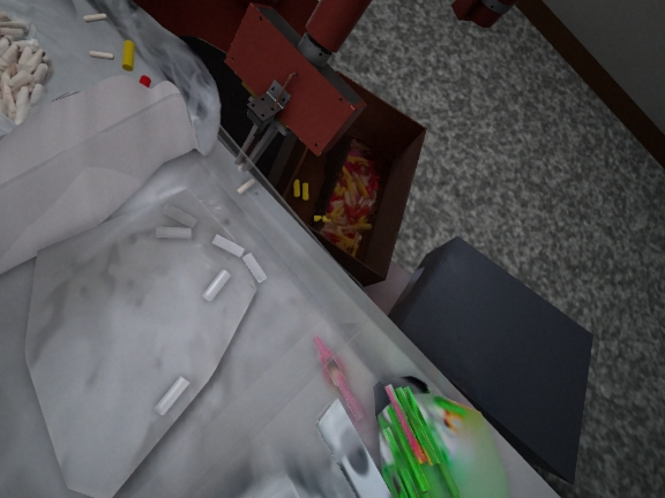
Prompt: Given the point at (x=305, y=201) and the point at (x=80, y=253), return the one closer to the camera.
Response: point at (x=80, y=253)

Prompt: What is the depth value of the flat silvery-white rectangle near (x=358, y=476)? Answer in mm. Number only.
Response: 443

Prompt: Give me the depth of the point at (x=174, y=332). Answer in mm. Number only.
Response: 437

Prompt: Which has the larger distance to the camera, the point at (x=228, y=36) or the point at (x=118, y=478)?
Response: point at (x=228, y=36)

Prompt: How far does the camera sit from the point at (x=223, y=344)? Answer in mm. Number only.
Response: 460

Prompt: Does the point at (x=125, y=417) sit beyond the 850 mm mark from the camera? Reply YES or NO.
Response: NO

